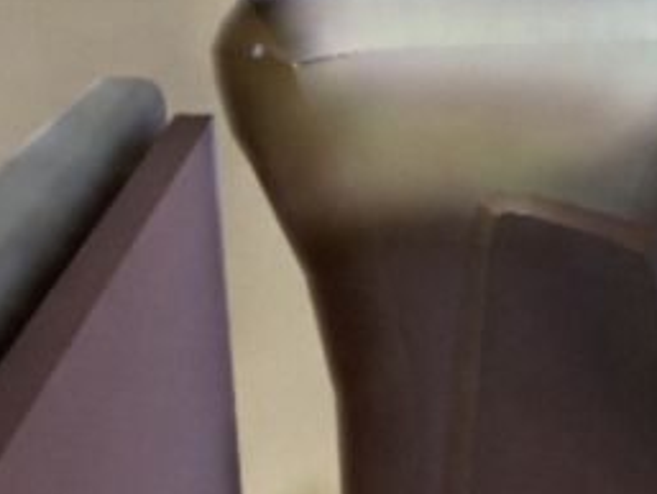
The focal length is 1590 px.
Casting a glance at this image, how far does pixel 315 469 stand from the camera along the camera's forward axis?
17.9cm

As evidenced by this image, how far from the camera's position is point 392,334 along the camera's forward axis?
0.270 feet

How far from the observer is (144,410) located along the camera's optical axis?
0.221 feet

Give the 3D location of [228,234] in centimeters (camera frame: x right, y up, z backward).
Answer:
(-1.1, 0.1, -17.7)

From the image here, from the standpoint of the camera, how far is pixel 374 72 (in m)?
0.08

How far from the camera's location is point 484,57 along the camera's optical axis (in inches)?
3.18

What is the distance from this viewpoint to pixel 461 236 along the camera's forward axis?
0.267 ft

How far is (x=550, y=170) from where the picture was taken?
0.266ft

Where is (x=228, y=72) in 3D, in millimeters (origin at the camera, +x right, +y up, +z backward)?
(-5, 9, -83)

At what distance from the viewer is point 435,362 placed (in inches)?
3.23

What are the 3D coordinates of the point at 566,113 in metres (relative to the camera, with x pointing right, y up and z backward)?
(0.012, 0.007, -0.081)

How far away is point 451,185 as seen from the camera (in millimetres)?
81
